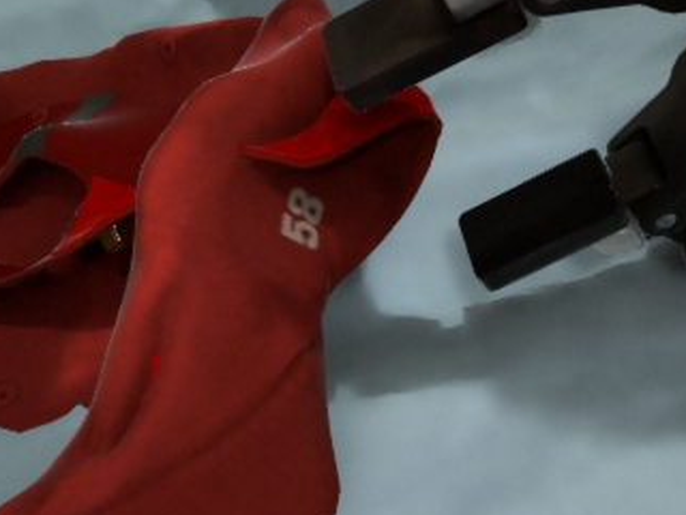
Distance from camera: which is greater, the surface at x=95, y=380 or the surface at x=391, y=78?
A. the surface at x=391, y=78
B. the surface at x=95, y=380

B

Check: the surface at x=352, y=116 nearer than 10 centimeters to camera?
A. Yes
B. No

B

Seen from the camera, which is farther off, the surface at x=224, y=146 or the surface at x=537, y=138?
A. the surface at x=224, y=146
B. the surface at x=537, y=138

B

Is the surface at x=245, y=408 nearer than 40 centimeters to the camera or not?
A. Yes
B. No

A

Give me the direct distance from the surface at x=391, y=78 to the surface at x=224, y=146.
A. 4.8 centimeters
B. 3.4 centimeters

A

